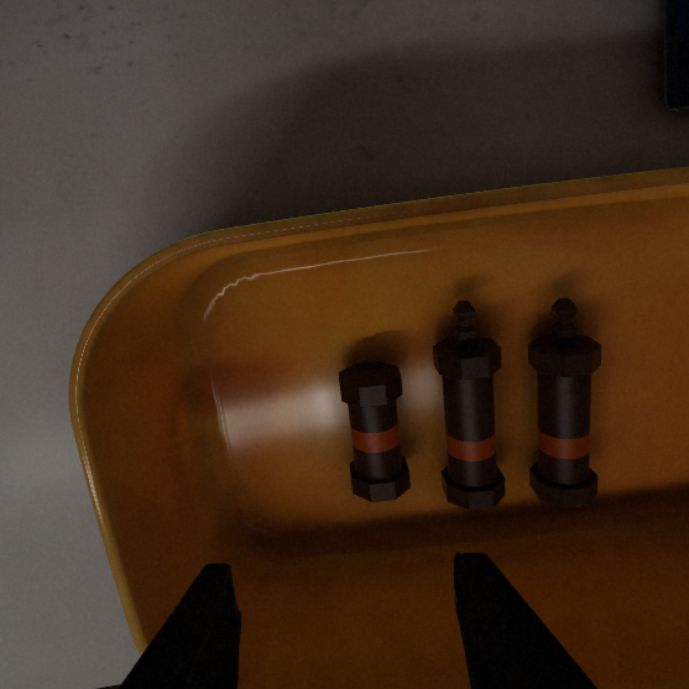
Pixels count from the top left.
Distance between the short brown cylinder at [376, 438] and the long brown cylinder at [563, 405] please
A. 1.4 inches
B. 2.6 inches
B. 2.6 inches
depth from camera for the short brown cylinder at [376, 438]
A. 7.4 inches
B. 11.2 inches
A. 7.4 inches
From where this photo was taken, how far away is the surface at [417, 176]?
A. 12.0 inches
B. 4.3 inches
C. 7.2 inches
C. 7.2 inches
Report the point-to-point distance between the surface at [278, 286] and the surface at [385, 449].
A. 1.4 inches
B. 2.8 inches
B. 2.8 inches
